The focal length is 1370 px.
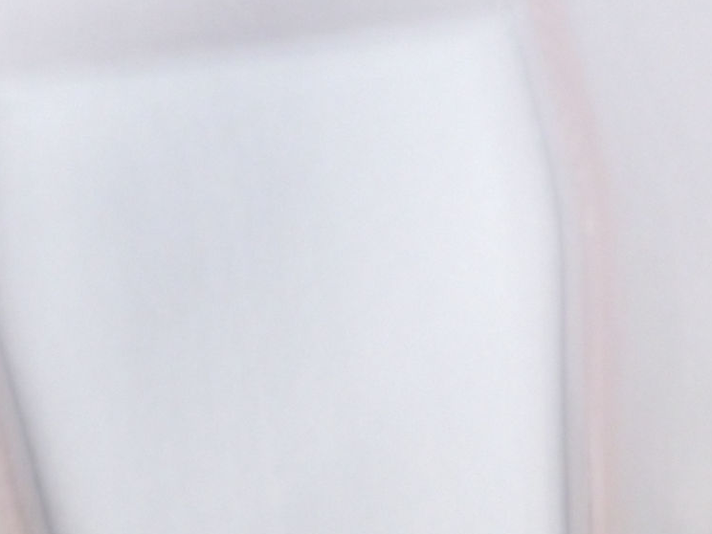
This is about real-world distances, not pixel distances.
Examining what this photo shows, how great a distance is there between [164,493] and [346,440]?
1.08 inches

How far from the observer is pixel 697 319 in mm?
210

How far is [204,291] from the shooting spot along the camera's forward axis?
0.207 meters

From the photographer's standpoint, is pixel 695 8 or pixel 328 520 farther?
pixel 695 8

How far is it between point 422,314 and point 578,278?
0.94 inches

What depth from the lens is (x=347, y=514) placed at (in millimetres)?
194

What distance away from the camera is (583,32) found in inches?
8.92

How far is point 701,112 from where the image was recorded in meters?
0.224

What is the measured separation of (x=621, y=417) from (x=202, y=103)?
81 millimetres

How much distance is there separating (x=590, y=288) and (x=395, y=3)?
60 millimetres

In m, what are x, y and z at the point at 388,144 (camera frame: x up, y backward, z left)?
(0.019, -0.217, -0.005)

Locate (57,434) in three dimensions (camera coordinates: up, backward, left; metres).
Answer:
(-0.025, -0.198, 0.044)

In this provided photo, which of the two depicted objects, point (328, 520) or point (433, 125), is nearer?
point (328, 520)

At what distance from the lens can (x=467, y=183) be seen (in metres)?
0.215

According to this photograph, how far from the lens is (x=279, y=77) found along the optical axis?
0.222 metres

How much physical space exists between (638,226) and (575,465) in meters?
0.040

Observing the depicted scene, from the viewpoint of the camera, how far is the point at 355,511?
0.195m

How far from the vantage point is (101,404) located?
0.199 metres

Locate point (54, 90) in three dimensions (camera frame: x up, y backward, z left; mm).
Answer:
(29, -221, 49)

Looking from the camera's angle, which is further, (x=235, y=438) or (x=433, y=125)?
(x=433, y=125)

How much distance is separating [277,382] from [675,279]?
6.3 cm
